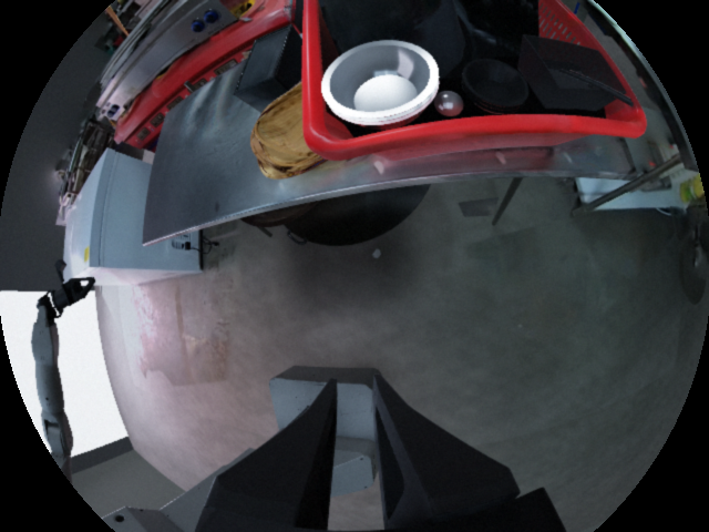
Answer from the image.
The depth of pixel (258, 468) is 3.8 centimetres.
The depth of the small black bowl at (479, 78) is 18.9 centimetres.
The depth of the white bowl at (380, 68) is 22.0 centimetres.
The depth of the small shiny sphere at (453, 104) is 19.5 centimetres.
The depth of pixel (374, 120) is 19.4 centimetres.
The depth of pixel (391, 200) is 87.1 centimetres.
